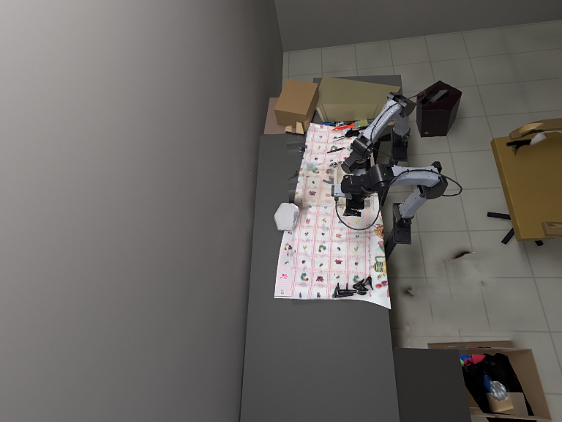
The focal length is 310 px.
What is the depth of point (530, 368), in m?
1.551
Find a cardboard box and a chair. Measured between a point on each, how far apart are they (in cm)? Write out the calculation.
Cardboard box: pixel (293, 111), depth ≈ 172.0 cm
Chair: pixel (536, 180), depth ≈ 178.2 cm
Difference across the image ≈ 144.7 cm
Depth difference = 178.2 - 172.0 = 6.2 cm
Total distance = sqrt(difference across the image^2 + depth difference^2) = sqrt(144.7^2 + 6.2^2) = 144.8 cm
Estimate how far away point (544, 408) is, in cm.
146.3
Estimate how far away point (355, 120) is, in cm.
179.2
